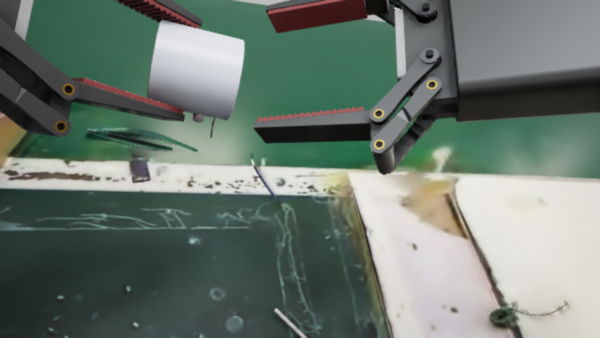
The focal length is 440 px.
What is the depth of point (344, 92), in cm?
81.1
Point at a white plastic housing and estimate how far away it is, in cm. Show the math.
Position in the image: (180, 65)
Opposite edges: (150, 69), (237, 91)
Size in pixels = √((237 - 150)² + (91 - 69)²) = 90 px
Real size ≈ 5.5 cm
Distance = focal length × real size / size in pixels = 440 × 5.5 / 90 = 26.9 cm
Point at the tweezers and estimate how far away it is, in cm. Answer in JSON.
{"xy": [101, 133], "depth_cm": 59.8}
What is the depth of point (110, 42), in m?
0.747
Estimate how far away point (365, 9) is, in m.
0.306
